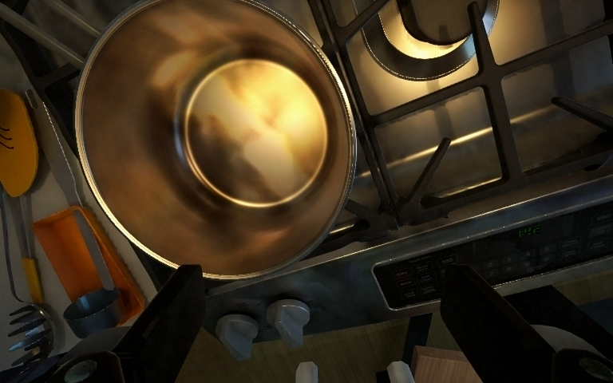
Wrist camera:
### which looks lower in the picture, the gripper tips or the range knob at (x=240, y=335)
In the picture, the range knob at (x=240, y=335) appears lower than the gripper tips.

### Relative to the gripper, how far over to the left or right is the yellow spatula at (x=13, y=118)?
31.9 cm left.

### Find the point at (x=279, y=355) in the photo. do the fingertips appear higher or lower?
The fingertips are higher in the photo.

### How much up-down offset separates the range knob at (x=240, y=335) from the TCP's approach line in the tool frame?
Moving 20.6 cm down aligns it.

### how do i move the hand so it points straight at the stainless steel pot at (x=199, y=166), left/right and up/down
10.9 cm left and 0.5 cm up should do it.

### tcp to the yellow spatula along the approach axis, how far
Roughly 22.4 cm.

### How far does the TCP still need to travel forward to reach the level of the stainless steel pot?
Roughly 17.8 cm ahead of the tips.

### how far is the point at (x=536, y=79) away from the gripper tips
Approximately 33.2 cm.

